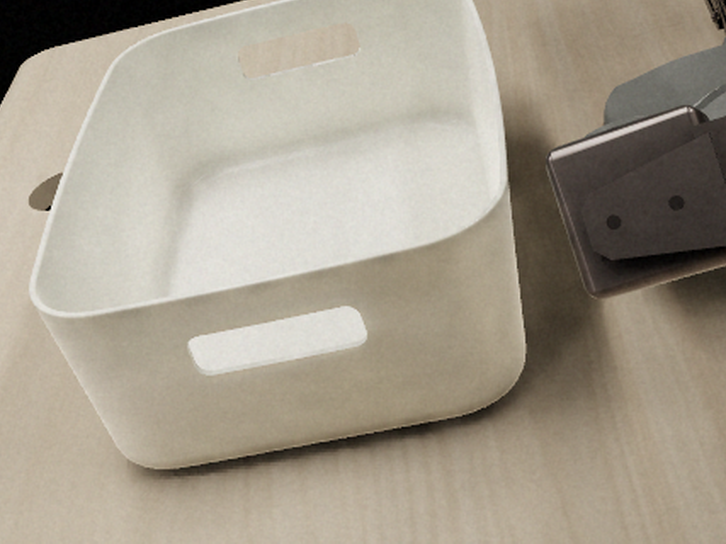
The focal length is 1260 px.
To pick up the white plastic basket at pixel (x=165, y=223), how wide is it across in centimetres?
22.5 centimeters
Range to the white plastic basket at pixel (x=165, y=223) in centimetres?
70.2 centimeters
